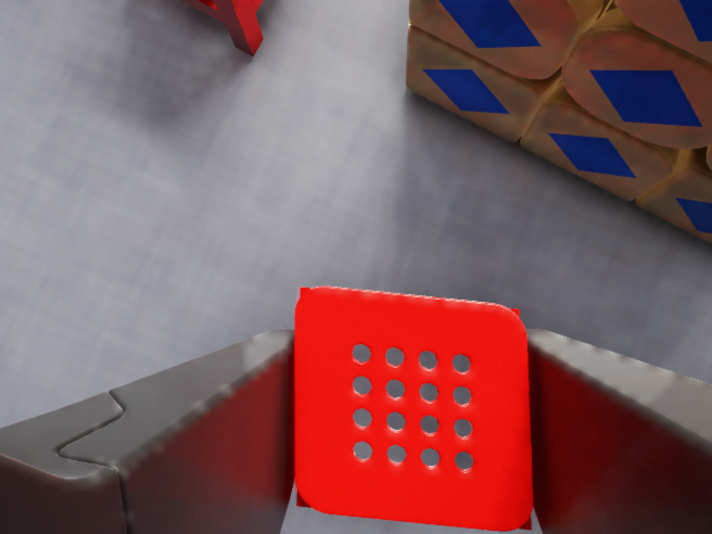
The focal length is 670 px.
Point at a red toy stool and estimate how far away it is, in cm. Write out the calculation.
Pixel: (333, 372)
Opposite edges: (295, 408), (529, 409)
Size in the image = sqrt((529 - 295)^2 + (409 - 408)^2) = 234 px
Physical size ≈ 2.7 cm
Distance = focal length * physical size / size in the image = 670 * 2.7 / 234 = 7.7 cm
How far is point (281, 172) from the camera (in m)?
0.15
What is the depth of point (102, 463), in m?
0.04
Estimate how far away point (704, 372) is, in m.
0.15
